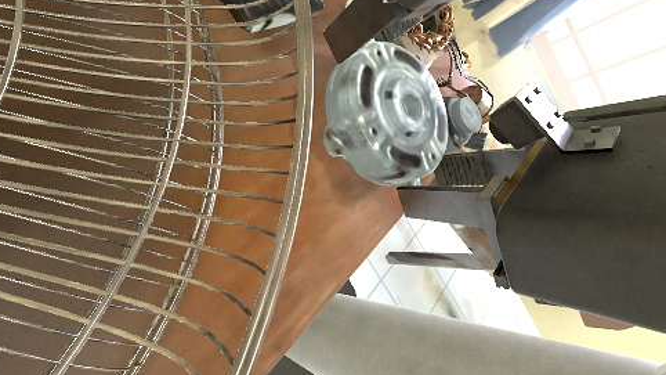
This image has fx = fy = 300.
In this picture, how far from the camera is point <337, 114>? 0.193 m
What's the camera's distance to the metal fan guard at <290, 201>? 0.103 m
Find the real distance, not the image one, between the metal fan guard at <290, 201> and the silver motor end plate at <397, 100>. 0.130 m
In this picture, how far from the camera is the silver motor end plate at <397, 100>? 0.201 m
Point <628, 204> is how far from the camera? 0.111 m
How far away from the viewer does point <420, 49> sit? 0.274 m
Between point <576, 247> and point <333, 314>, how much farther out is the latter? 0.533 m
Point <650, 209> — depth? 0.105 m
